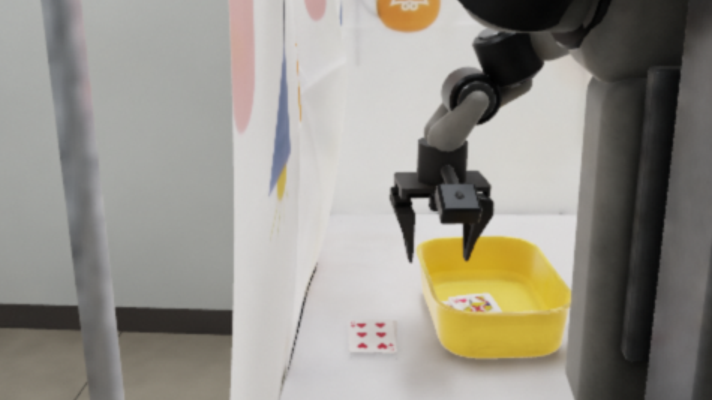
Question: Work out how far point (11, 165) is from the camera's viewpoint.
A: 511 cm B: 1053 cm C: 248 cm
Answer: C

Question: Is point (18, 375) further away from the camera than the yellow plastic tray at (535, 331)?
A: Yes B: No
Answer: A

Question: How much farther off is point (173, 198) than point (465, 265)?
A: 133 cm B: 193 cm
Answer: A

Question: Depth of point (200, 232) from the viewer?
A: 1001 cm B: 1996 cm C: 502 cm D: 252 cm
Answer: D

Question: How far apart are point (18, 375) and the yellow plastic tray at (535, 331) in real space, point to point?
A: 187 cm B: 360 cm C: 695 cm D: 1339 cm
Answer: A

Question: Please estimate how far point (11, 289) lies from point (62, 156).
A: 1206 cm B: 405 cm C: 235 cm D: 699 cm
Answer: C

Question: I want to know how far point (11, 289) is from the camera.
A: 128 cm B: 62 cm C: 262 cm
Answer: C

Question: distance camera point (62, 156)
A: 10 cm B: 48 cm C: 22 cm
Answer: B

